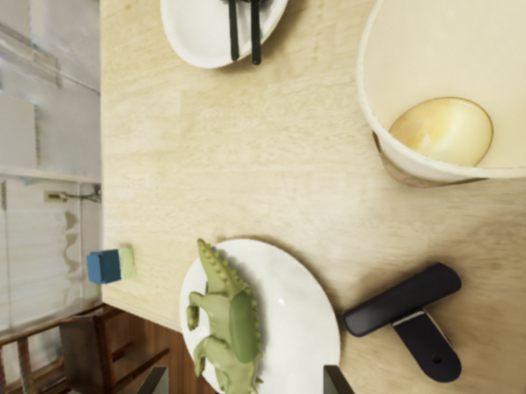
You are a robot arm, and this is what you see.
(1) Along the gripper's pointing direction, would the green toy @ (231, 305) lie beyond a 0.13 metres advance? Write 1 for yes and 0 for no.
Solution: 0
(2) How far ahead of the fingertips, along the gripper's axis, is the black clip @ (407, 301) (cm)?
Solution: 3.6
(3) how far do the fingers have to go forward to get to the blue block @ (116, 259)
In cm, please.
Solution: 16.6
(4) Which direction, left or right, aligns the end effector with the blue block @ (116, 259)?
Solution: left
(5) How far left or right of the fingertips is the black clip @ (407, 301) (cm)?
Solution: right by 11.8
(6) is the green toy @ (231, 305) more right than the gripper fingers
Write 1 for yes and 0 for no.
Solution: 0
